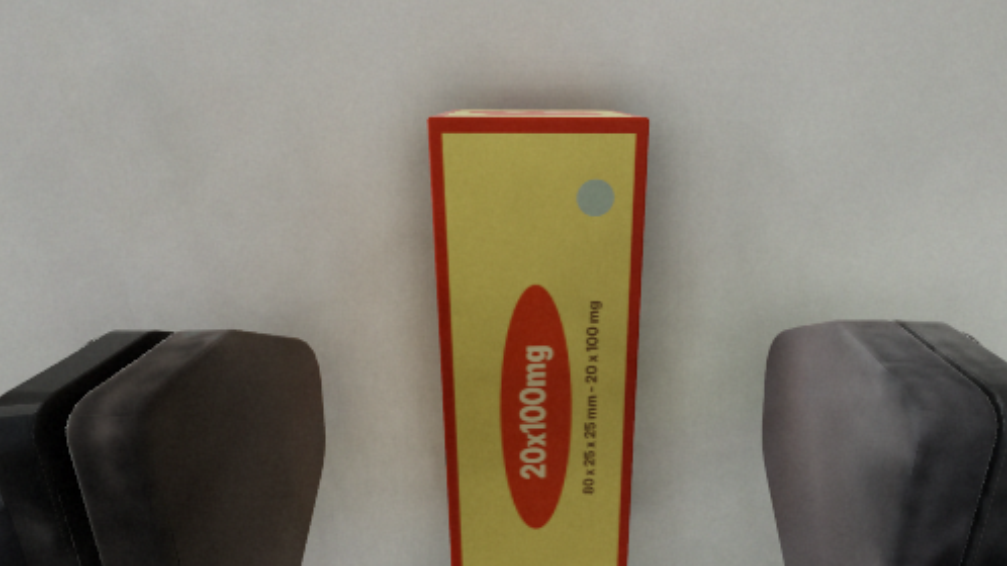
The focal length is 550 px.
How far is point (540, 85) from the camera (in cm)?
9.1
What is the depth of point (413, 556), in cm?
11.4
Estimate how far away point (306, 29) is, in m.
0.086
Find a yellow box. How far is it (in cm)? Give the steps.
Pixel: (502, 223)
Edge pixels: (440, 375), (636, 375)
Span in the image = 636 - 440 = 196 px
True span ≈ 2.7 cm
Distance = focal length × true span / span in the image = 550 × 2.7 / 196 = 7.6 cm
